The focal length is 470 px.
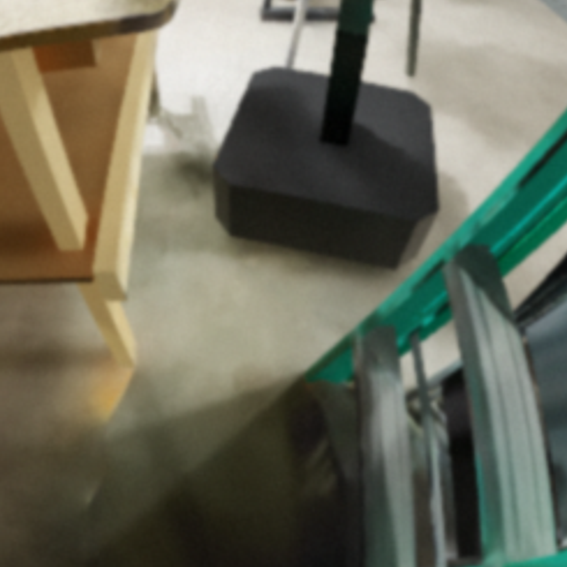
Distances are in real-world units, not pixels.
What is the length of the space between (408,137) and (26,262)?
1.09 meters

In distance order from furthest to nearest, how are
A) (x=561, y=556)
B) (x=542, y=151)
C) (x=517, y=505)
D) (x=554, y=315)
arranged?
(x=554, y=315)
(x=542, y=151)
(x=517, y=505)
(x=561, y=556)

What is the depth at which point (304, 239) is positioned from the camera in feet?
4.22

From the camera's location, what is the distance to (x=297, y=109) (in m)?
1.36

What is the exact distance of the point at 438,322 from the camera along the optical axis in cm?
89.5

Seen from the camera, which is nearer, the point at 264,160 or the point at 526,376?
the point at 526,376

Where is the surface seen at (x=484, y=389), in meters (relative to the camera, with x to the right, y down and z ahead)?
(0.254, 0.134, 0.549)

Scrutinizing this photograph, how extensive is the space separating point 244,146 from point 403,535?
1.01 metres

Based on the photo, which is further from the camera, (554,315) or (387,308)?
(387,308)

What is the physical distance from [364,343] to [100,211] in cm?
54.9

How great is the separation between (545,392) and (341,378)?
54.7cm

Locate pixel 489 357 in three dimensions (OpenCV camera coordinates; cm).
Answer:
(27.0, 9.8, 57.6)

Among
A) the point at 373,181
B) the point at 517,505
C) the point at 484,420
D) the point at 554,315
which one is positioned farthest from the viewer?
the point at 373,181

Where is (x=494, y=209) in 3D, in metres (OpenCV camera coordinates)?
(0.281, -0.094, 0.582)

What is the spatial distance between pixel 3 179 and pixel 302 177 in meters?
0.72

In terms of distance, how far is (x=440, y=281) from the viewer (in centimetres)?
78.2

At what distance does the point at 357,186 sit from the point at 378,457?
0.69 meters

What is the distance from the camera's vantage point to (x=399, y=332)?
3.013 feet

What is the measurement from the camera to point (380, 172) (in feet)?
4.05

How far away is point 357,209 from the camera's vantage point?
1.15 meters

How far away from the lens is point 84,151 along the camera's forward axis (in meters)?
0.85

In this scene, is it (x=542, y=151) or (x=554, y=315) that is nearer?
(x=542, y=151)

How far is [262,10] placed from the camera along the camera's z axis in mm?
2147
